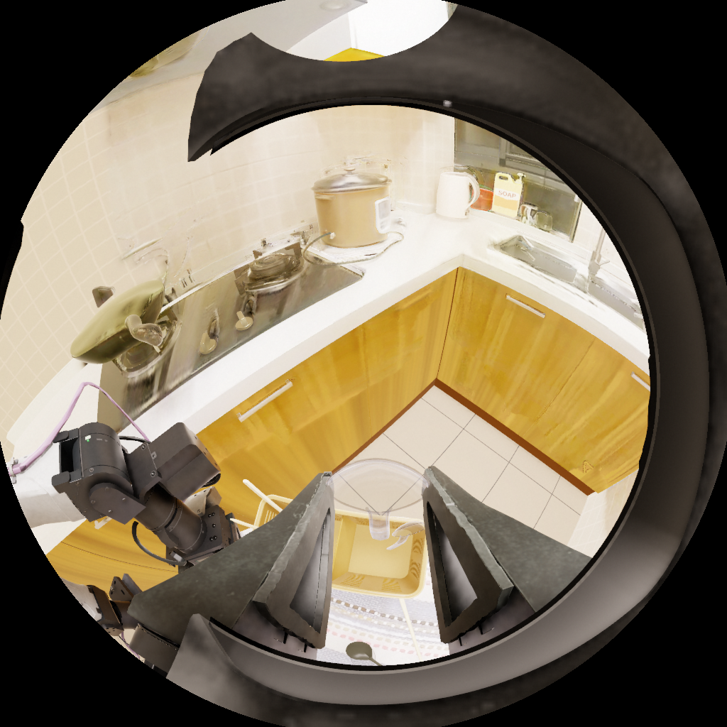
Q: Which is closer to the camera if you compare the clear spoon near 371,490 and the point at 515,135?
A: the point at 515,135
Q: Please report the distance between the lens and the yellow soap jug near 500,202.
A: 1033 millimetres
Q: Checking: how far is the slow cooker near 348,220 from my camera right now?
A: 749 millimetres
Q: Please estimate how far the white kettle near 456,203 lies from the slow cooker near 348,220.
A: 607 millimetres
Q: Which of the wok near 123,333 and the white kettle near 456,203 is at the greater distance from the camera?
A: the white kettle
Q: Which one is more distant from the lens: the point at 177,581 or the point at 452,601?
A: the point at 452,601
